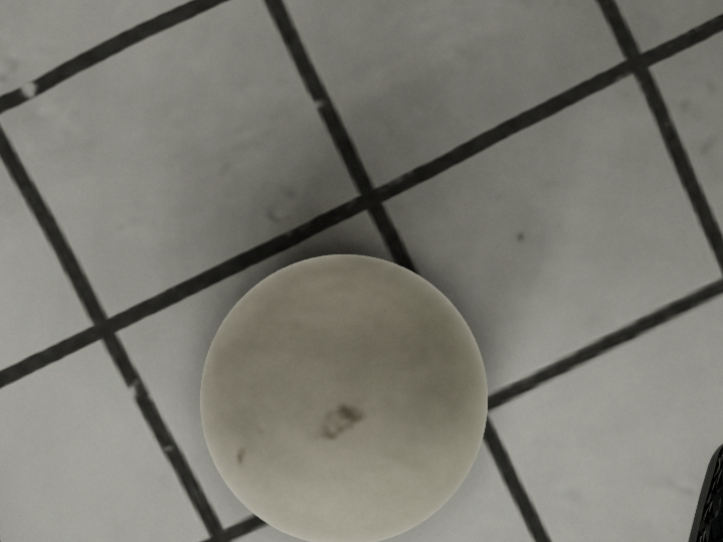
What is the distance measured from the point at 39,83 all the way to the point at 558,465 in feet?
0.34

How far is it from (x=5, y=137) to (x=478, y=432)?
0.08 metres

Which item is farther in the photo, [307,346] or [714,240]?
[714,240]

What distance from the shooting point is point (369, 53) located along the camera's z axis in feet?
0.41

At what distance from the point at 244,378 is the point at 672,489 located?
8.2cm

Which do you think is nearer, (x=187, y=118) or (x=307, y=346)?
(x=307, y=346)

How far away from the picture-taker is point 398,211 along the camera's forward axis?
0.418 ft

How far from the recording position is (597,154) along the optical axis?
129mm

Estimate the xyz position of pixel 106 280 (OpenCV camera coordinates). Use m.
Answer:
(-0.041, 0.001, 0.126)

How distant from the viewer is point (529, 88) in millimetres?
127

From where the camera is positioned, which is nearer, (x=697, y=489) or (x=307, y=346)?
(x=307, y=346)

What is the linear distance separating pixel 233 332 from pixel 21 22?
0.06 meters

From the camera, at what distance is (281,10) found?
4.84 inches

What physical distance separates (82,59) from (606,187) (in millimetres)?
86

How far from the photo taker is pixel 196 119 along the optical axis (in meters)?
0.12

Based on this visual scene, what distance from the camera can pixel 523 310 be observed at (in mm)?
131

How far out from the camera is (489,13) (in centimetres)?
12.5

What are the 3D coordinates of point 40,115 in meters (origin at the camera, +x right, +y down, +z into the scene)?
(-0.050, -0.024, 0.123)

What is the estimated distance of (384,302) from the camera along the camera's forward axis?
97mm

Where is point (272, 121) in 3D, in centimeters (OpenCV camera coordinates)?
(-1.4, -2.4, 12.5)

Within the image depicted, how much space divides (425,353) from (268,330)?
19 millimetres
